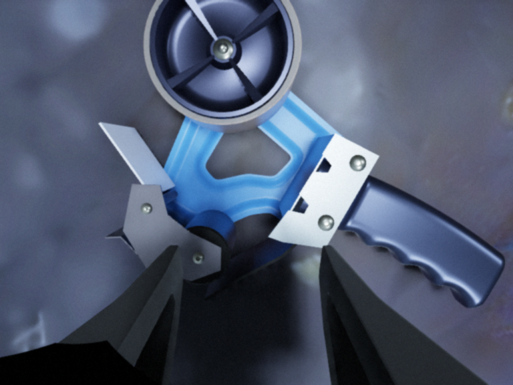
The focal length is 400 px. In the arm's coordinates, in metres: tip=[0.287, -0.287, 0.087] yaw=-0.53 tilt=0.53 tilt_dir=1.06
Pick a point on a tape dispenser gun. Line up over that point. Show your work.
Tape dispenser gun: pixel (465, 265)
Spot straight below the gripper: (255, 201)
Offset right in the image ≈ 0.118 m
Offset up in the image ≈ -0.029 m
Image right, in the arm's axes = (cos(yaw), sin(yaw)) = (cos(-0.53), sin(-0.53)) = (0.863, -0.506)
Image up, in the arm's axes = (-sin(yaw), cos(yaw)) = (0.506, 0.863)
Move = offset right × image right + offset up × image up = 0.118 × (0.863, -0.506) + (-0.029) × (0.506, 0.863) = (0.087, -0.085) m
Goal = tip + move = (0.287, -0.287) + (0.087, -0.085) = (0.374, -0.372) m
Length of the move = √(0.087² + (-0.085)²) = 0.122 m
Already lined up (within 0.02 m)? 0.122 ≥ 0.02, so no
